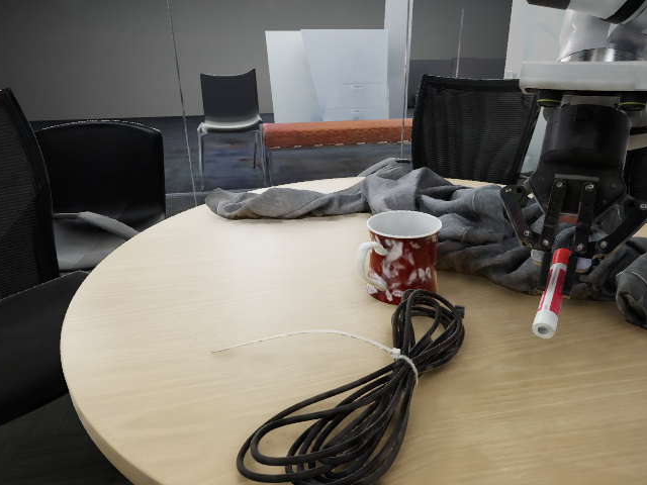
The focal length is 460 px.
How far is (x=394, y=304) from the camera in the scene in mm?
561

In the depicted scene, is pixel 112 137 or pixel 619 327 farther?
pixel 112 137

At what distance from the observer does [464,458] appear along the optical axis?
35.2 centimetres

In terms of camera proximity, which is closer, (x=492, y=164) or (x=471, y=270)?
(x=471, y=270)

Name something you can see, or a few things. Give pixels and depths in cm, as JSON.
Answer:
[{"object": "black coiled cable", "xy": [401, 381], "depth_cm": 38.7}, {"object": "red mug", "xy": [392, 260], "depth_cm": 54.3}]

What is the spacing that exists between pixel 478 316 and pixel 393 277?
10.9 cm

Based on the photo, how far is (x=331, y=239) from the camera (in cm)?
76.2

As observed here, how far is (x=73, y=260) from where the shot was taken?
1449 mm

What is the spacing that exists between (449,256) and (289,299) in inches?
8.73

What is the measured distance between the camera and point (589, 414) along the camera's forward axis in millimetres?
386

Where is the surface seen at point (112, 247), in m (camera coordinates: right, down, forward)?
(-0.709, 0.015, 1.583)

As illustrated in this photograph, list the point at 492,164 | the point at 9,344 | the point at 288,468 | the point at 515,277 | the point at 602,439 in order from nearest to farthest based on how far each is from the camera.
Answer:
the point at 288,468
the point at 602,439
the point at 515,277
the point at 9,344
the point at 492,164

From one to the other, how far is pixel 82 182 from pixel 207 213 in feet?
3.446

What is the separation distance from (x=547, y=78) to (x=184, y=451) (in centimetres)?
42.5

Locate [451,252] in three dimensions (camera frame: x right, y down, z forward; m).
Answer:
(0.173, 0.013, 0.614)

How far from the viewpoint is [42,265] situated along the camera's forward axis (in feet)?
4.055

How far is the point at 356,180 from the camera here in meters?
1.096

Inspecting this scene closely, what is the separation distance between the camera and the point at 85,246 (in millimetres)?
1619
